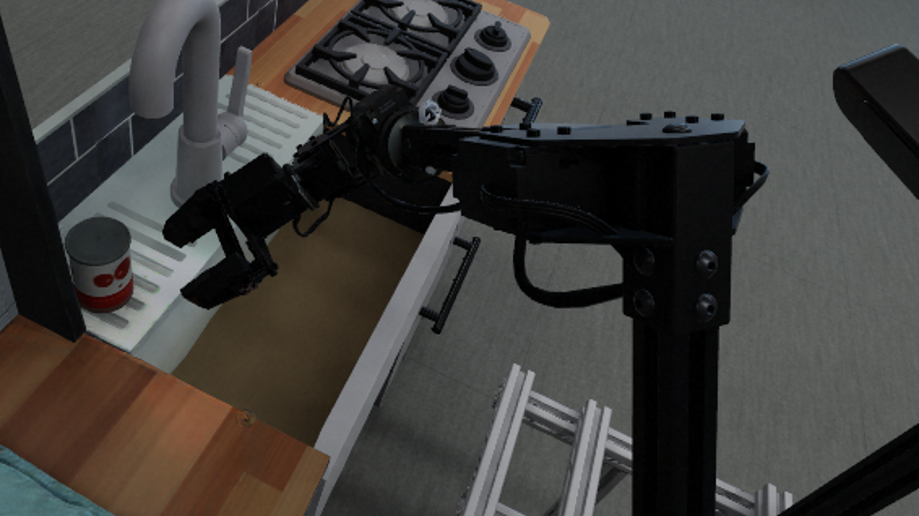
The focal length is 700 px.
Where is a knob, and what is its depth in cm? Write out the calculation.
Position in the image: (471, 67)
Edges: (458, 57), (493, 74)
Apparent span = √((493 − 458)² + (74 − 57)²) = 39 px
Actual span ≈ 4.6 cm
Distance from the camera = focal length × actual span ÷ apparent span = 700 × 4.6 ÷ 39 = 82.6 cm
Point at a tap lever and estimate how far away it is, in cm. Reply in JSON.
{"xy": [242, 75], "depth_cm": 60.0}
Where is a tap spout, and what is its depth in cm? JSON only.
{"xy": [189, 20], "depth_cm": 44.3}
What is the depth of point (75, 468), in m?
0.443
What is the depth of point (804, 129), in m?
1.932
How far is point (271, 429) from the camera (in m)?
0.487
